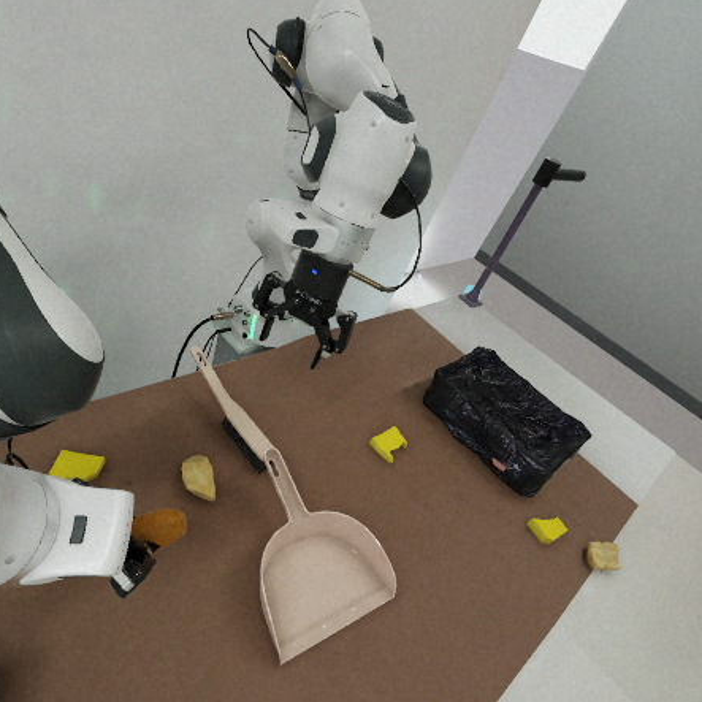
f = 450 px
the brush at (254, 439) camera depth ... 79.6 cm
depth order the black bag lined bin at (512, 447) vs the surface at (192, 461) - farther ... The black bag lined bin at (512, 447)
the beige dustpan at (300, 558) to the brush at (254, 439) dist ... 22.1 cm
nearer item, the surface at (289, 265) vs the beige dustpan at (300, 558) ... The beige dustpan at (300, 558)
the black bag lined bin at (512, 447) → the surface at (409, 626) length ... 45.4 cm
